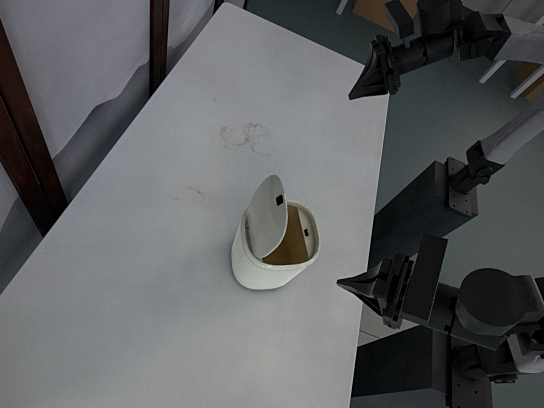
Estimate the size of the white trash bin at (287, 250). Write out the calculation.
Actual size ≈ 18.6 cm
Edges: (233, 273), (305, 205)
Size in pixels = √((305 − 233)² + (273 − 205)²) = 99 px
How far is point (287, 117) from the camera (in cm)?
96.8
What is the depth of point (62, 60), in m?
0.61
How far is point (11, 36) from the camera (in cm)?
48.6
